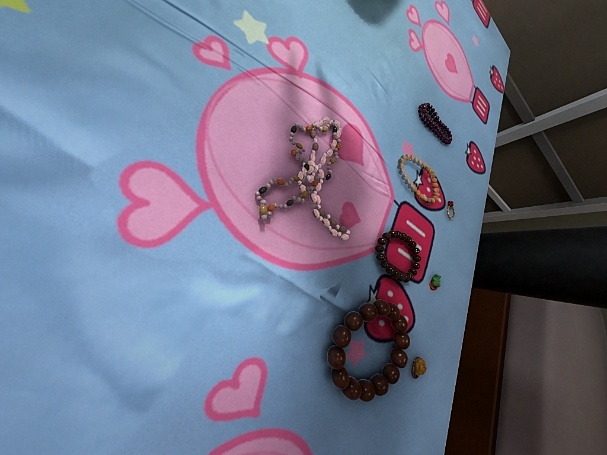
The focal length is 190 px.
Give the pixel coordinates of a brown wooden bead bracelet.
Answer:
(338,375)

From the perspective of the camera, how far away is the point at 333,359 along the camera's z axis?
0.551 feet

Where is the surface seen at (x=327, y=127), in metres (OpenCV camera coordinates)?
(0.026, -0.108, 0.203)

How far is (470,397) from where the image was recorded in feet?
3.345

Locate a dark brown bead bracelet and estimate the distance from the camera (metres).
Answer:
(413, 244), 0.234 metres

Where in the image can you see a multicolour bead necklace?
(270, 208)

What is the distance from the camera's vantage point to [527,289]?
34.1 cm

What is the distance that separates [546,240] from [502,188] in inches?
35.22

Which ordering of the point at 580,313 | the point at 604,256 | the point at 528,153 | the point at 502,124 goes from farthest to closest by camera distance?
the point at 580,313 → the point at 528,153 → the point at 502,124 → the point at 604,256

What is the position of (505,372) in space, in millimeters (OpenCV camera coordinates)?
(1043, 747, 973)

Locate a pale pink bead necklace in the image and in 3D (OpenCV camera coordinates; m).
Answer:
(320, 213), at (0.017, -0.014, 0.187)

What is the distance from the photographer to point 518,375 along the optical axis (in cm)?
93.5

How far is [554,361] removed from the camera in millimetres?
890

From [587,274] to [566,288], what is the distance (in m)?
0.036

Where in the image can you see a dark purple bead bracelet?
(434,127)

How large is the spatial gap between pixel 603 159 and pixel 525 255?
0.838m

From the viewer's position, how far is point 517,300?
1.069 metres

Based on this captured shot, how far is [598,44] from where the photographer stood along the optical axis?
490 millimetres

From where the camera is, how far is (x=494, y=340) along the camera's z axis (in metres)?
1.056

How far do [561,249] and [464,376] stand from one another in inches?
48.71

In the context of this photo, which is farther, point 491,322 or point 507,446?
point 491,322

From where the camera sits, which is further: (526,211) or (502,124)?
(526,211)
